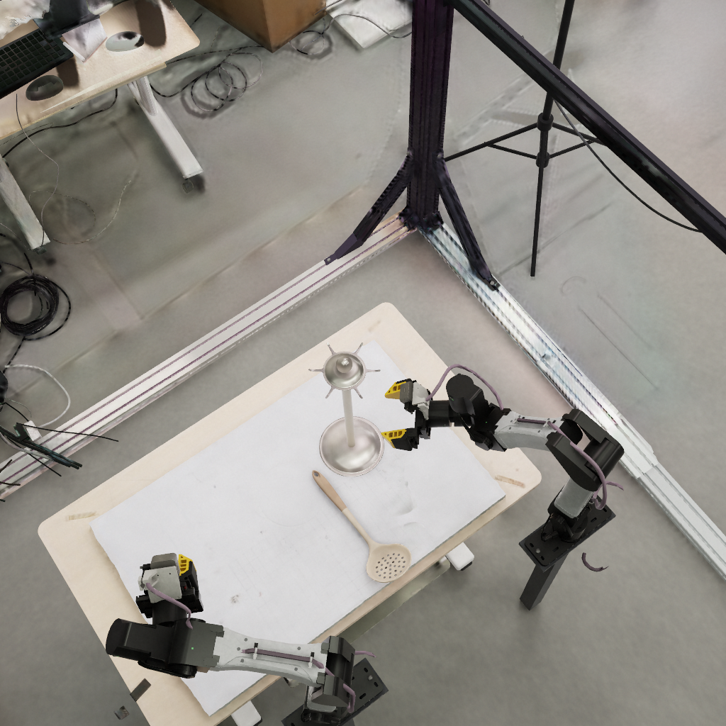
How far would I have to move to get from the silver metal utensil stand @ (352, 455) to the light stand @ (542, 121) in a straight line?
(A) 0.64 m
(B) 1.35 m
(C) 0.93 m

B

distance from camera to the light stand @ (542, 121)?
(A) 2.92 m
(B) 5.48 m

A

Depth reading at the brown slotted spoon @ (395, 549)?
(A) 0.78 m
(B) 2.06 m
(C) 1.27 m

B

